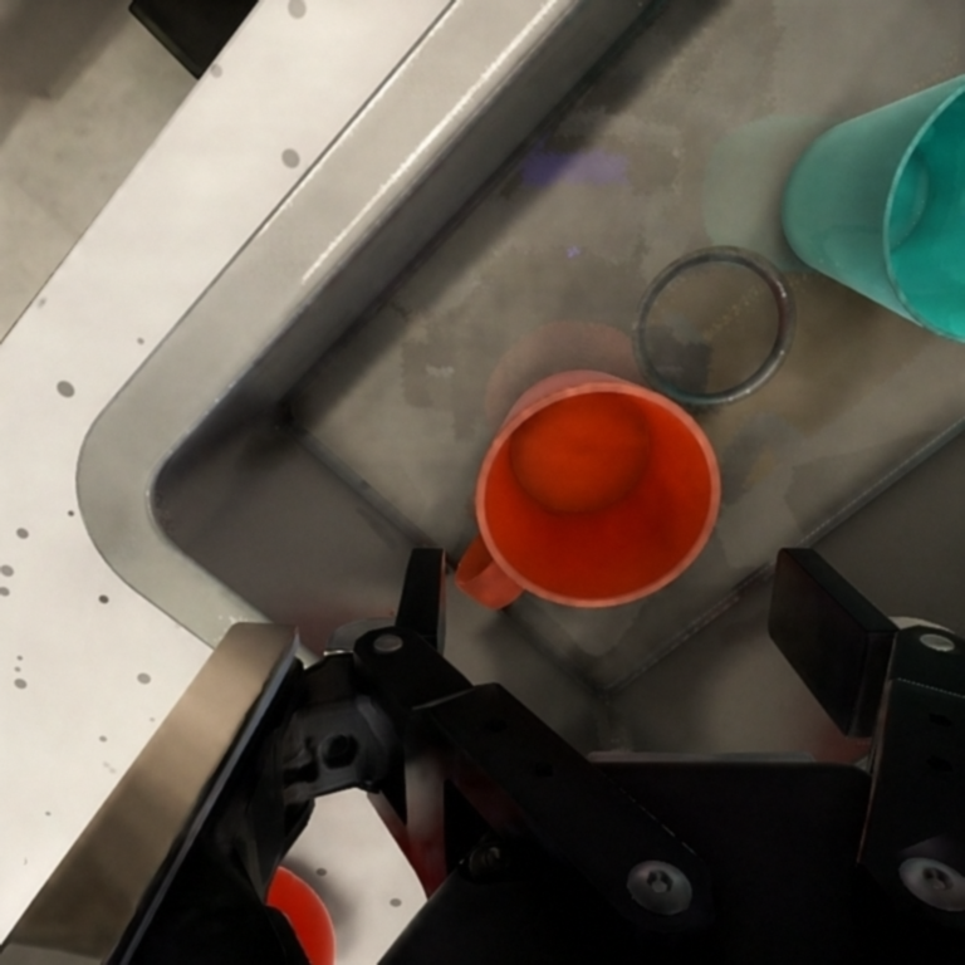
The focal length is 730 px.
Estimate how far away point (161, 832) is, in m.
0.072
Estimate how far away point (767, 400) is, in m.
0.208
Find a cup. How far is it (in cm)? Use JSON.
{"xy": [550, 522], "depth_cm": 21.1}
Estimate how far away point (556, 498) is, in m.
0.216
